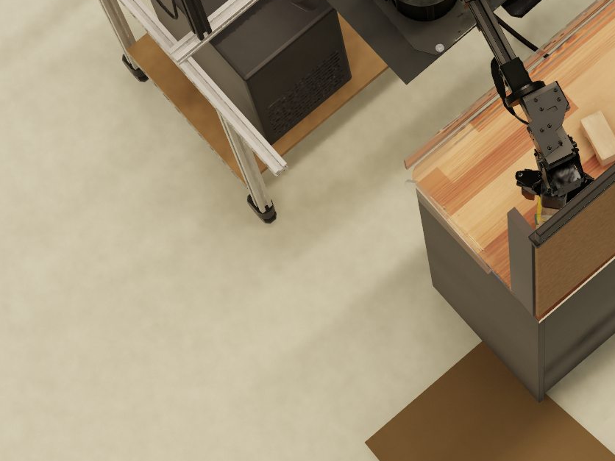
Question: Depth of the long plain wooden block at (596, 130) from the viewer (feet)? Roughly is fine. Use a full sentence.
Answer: The range from the camera to the long plain wooden block at (596, 130) is 10 ft.

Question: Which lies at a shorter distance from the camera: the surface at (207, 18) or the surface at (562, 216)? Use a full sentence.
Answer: When the surface at (207, 18) and the surface at (562, 216) are compared by distance to the camera, the closer is the surface at (562, 216).

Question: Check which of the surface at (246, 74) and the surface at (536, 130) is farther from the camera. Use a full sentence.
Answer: Measured from the camera, the farther of the surface at (246, 74) and the surface at (536, 130) is the surface at (246, 74).

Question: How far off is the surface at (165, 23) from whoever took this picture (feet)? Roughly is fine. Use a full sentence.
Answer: In this image, the depth of the surface at (165, 23) is roughly 12 ft.

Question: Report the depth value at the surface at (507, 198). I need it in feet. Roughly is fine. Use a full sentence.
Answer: The surface at (507, 198) lies at roughly 10 ft from the camera.

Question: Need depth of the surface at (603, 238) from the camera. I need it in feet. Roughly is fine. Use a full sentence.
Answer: In this image, the depth of the surface at (603, 238) is roughly 10 ft.

